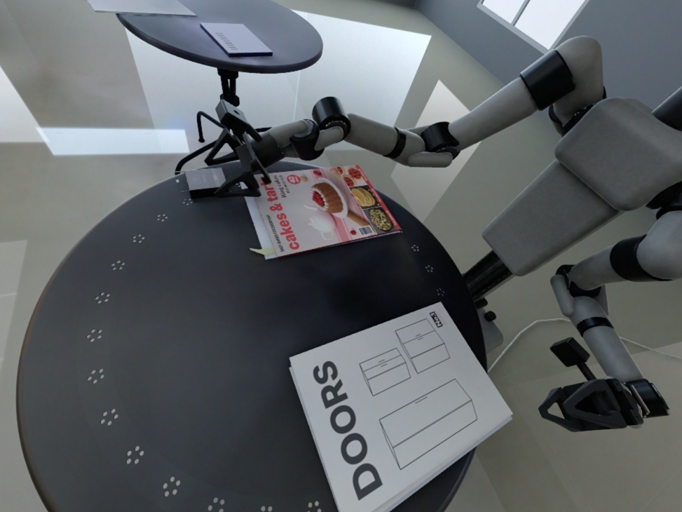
the book at (232,43) distance to camera	89.9 centimetres
sensor-to-small box at (193,182) distance	52.6 centimetres
the white booklet at (399,379) range from camera	42.9 centimetres
distance the small box at (193,182) to the surface at (264,411)	41.5 centimetres
the surface at (264,411) distance to camera	36.7 centimetres
